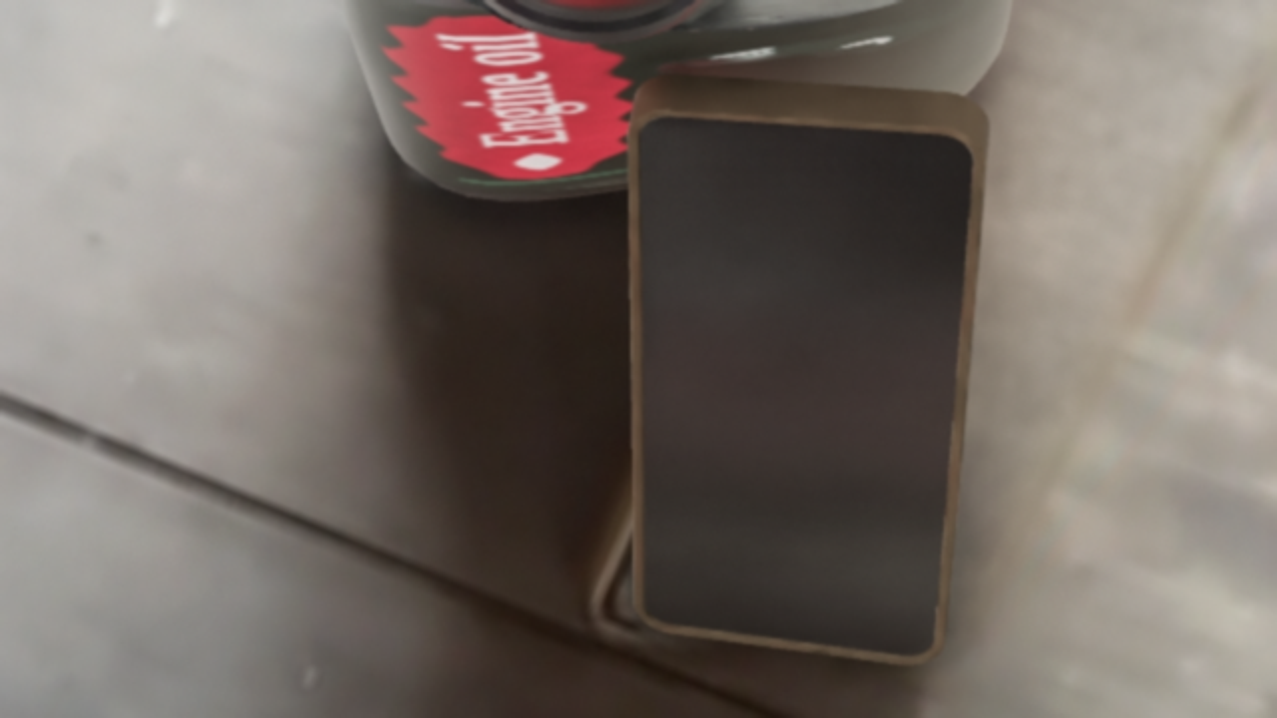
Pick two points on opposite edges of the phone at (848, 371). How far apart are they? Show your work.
Real span ~ 6.1 cm
Edges: (630, 354), (969, 381)
Apparent span = sqrt((969 - 630)**2 + (381 - 354)**2) = 340 px
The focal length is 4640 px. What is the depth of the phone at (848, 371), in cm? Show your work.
Depth = focal length * real span / apparent span = 4640 * 6.1 / 340 = 83.2 cm
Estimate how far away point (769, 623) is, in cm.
88.3
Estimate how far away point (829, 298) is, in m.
0.812
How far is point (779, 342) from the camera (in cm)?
82.3
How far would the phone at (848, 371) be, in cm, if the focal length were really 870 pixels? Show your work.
Depth = focal length * real span / apparent span = 870 * 6.1 / 340 = 15.6 cm
